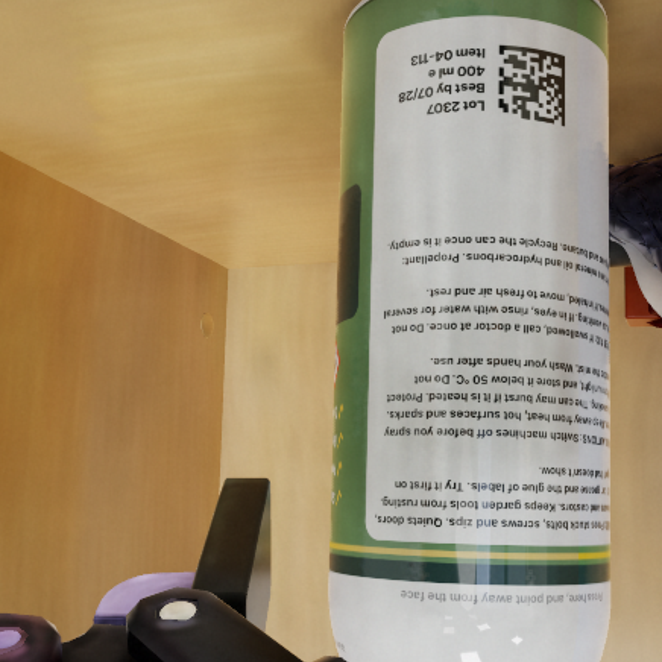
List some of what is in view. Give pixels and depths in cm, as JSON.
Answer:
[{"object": "spray can", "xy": [504, 551], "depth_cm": 19.7}]

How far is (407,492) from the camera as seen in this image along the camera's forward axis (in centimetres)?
20.3

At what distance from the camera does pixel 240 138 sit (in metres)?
0.331

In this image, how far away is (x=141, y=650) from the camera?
107mm

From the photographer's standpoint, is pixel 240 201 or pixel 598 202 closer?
pixel 598 202

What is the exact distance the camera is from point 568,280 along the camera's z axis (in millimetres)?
211

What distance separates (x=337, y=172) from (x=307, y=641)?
0.767 feet

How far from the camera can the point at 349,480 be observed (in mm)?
215

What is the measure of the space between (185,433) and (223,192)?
0.434 feet

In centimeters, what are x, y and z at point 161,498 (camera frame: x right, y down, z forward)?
(-7.7, 7.6, 44.3)

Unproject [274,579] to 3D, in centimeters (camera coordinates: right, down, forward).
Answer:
(-2.8, 12.3, 48.0)

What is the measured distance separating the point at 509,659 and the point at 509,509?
0.030 metres

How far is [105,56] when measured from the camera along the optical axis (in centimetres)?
27.3

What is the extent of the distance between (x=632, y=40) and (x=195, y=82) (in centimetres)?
12.1

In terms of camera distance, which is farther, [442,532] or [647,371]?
[647,371]

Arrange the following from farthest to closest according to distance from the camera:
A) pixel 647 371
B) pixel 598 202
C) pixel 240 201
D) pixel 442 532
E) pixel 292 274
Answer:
pixel 292 274, pixel 647 371, pixel 240 201, pixel 598 202, pixel 442 532

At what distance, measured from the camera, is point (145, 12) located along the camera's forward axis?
248 mm

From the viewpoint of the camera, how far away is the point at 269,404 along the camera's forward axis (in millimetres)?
496
